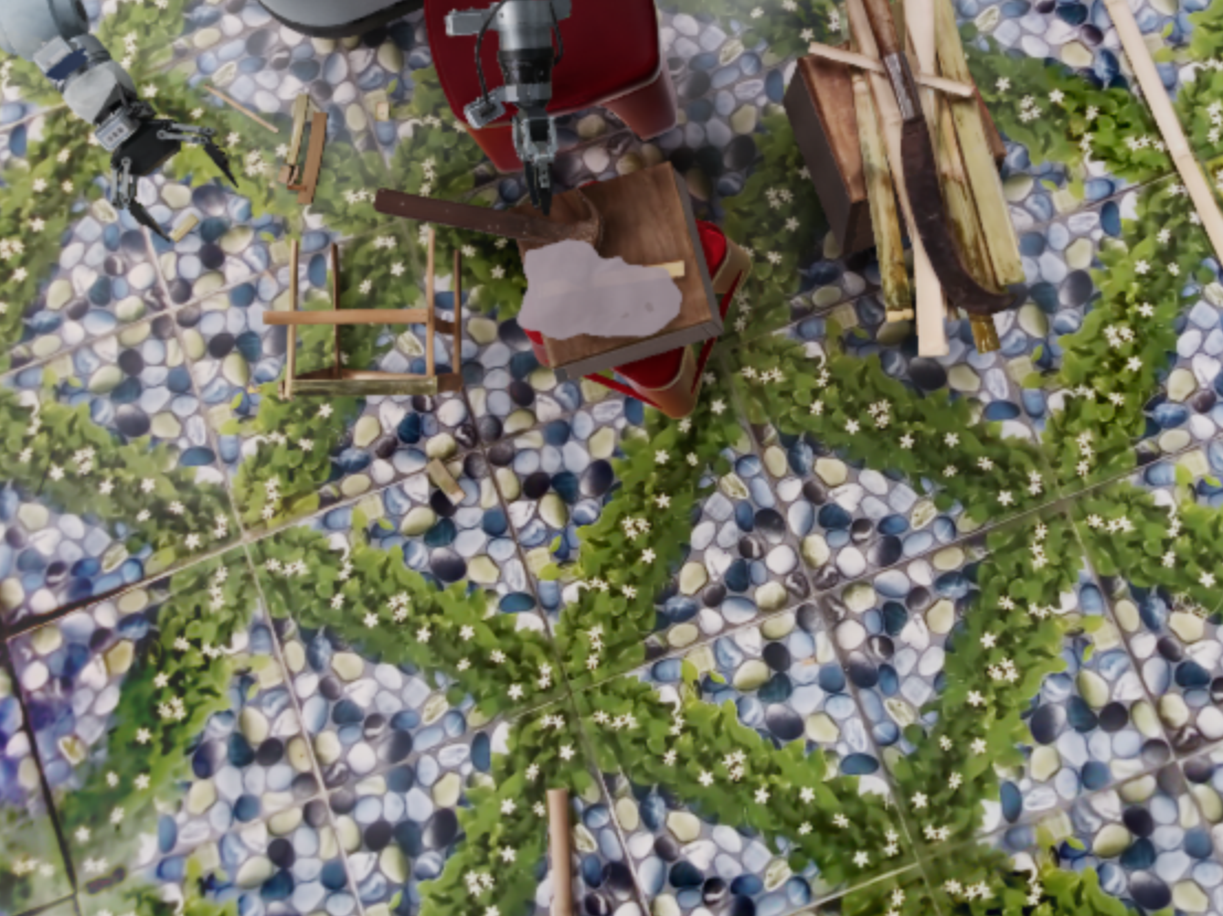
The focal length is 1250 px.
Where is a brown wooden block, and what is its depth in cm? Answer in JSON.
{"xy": [639, 235], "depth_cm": 161.5}
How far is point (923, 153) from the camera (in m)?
1.697
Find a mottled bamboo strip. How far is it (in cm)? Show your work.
Position in the image: (897, 312)
Opposite edges: (858, 66), (900, 319)
Size in pixels = √((900 - 858)² + (319 - 66)²) = 256 px
Physical size ≈ 36.4 cm
Depth = focal length · physical size / size in pixels = 1250 · 36.4 / 256 = 177.7 cm
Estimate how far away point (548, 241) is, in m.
1.603
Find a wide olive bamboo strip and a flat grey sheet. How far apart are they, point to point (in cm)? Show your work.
Wide olive bamboo strip: at (1009, 257), depth ≈ 168.7 cm
Flat grey sheet: at (568, 294), depth ≈ 152.0 cm
Gap in the image plane ≈ 58.3 cm
Depth gap = 168.7 - 152.0 = 16.7 cm
Distance = √(gap in the image plane² + depth gap²) = √(58.3² + 16.7²) = 60.6 cm
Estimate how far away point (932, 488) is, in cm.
191.5
